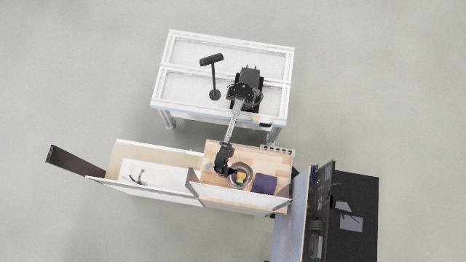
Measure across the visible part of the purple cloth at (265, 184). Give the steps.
Physical size ~ 10.0 cm
Edges: (253, 181), (275, 187)
Size in pixels = sqrt((275 - 253)**2 + (187 - 181)**2) = 23 px
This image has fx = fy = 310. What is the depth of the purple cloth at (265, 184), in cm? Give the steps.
Depth = focal length * physical size / size in pixels = 310 * 10.0 / 23 = 134.8 cm
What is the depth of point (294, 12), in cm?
231.3
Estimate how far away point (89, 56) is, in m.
2.163
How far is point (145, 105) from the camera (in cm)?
206.3
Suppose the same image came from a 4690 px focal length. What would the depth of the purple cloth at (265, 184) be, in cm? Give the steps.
Depth = focal length * physical size / size in pixels = 4690 * 10.0 / 23 = 2039.1 cm
